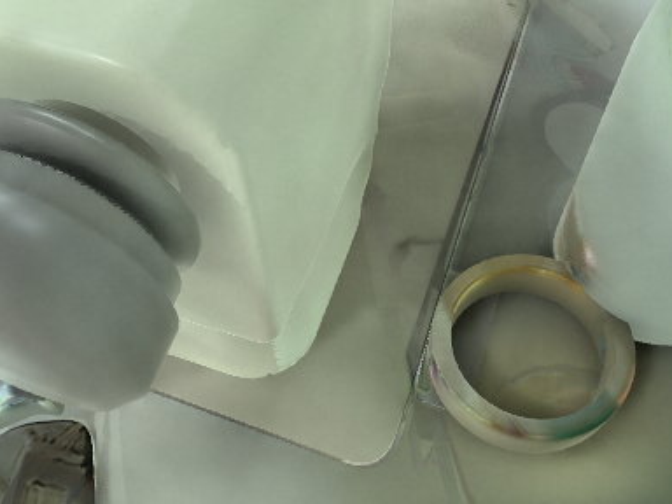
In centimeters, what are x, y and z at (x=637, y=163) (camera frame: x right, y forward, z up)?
(10.3, 25.7, 3.0)

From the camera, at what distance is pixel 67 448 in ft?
1.13

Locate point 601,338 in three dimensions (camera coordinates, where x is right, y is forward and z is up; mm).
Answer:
(126, 357, -41)

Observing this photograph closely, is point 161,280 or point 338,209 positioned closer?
point 161,280

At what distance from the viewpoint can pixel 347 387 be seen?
0.36m

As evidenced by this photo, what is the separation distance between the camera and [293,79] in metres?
0.20

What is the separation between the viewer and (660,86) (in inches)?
9.24

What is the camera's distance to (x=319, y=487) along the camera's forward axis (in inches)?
13.17

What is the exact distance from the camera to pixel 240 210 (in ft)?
0.67

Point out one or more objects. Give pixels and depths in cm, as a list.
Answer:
- tape roll [469,403]: 32.8 cm

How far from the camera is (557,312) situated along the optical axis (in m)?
0.37

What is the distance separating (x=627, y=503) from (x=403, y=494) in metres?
0.10

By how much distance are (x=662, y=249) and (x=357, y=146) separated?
0.411 feet

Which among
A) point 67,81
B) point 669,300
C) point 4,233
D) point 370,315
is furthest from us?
point 370,315

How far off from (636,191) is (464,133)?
0.567 ft

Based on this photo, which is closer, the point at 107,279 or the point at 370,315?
the point at 107,279

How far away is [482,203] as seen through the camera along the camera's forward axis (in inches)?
16.03
